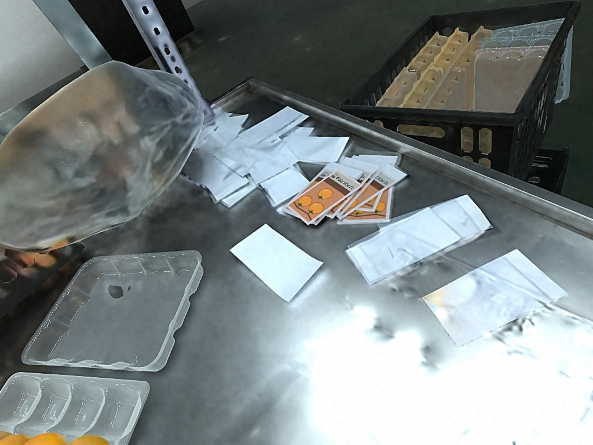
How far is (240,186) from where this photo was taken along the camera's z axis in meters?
0.627

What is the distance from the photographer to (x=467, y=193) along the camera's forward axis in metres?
0.482

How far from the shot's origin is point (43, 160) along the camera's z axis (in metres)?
0.429

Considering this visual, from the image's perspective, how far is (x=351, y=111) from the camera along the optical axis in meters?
0.767

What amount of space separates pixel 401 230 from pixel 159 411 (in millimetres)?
340

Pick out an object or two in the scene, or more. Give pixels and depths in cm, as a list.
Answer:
- clear container [113,326]: 50.6 cm
- backing papers [405,242]: 45.6 cm
- white paper [459,212]: 46.2 cm
- clear plastic bag [74,162]: 45.6 cm
- orange persimmon label [319,199]: 54.2 cm

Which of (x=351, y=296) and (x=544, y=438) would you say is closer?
(x=544, y=438)

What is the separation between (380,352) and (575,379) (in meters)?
0.159

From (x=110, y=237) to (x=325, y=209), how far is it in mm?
380

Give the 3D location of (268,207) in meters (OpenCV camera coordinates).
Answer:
(-0.042, -0.022, 0.579)

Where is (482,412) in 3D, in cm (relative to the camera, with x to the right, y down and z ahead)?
(15.4, 15.8, 31.6)

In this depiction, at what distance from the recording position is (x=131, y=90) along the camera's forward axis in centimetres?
50.9

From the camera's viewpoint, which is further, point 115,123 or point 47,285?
point 47,285

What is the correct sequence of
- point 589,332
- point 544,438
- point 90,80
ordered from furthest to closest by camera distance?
point 90,80, point 589,332, point 544,438

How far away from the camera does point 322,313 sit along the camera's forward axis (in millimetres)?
426

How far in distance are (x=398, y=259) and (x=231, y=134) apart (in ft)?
1.507

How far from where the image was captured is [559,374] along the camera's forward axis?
318 mm

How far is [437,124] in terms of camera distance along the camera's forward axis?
68.8 cm
